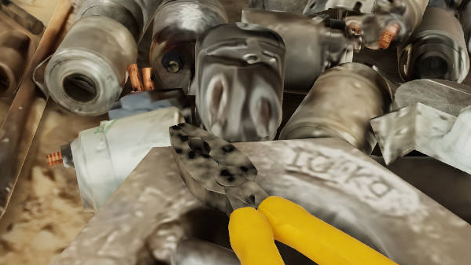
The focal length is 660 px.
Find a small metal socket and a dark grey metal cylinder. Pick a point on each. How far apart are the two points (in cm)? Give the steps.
Small metal socket: pixel (5, 72), depth ≈ 47.6 cm
Dark grey metal cylinder: pixel (248, 62), depth ≈ 39.8 cm
Gap in the image plane ≈ 16.5 cm
Depth gap = 47.6 - 39.8 = 7.8 cm
Total distance = sqrt(gap in the image plane^2 + depth gap^2) = sqrt(16.5^2 + 7.8^2) = 18.3 cm
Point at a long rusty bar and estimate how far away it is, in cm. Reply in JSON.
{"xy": [20, 117], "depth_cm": 43.8}
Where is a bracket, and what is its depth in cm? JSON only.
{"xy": [391, 138], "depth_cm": 35.9}
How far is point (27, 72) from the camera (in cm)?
48.5
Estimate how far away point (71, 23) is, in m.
0.552
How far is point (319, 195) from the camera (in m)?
0.272
